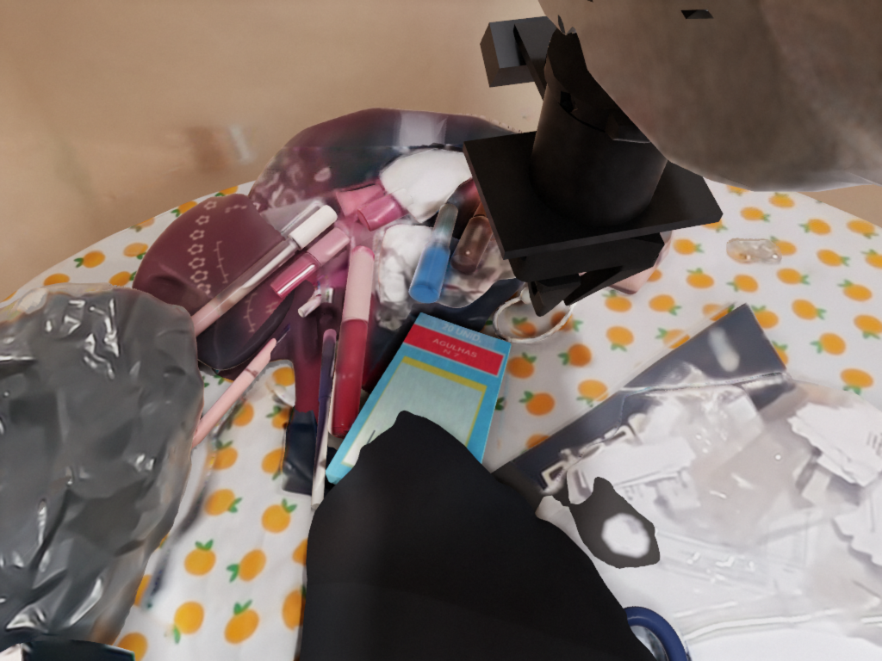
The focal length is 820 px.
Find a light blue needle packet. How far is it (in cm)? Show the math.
Location: (442, 379)
Edges: (374, 386), (484, 450)
Apparent size = sqrt((484 - 374)**2 + (450 - 386)**2) = 127 px
True size ~ 7.6 cm
Distance = focal length * true size / apparent size = 820 * 7.6 / 127 = 49.1 cm
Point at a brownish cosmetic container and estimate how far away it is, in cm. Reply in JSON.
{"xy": [476, 248], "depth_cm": 54.3}
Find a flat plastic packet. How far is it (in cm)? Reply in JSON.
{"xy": [711, 362], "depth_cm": 51.7}
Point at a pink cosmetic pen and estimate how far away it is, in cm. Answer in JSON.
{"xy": [236, 388], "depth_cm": 52.2}
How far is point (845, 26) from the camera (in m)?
0.10
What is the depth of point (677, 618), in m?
0.40
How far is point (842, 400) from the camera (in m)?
0.48
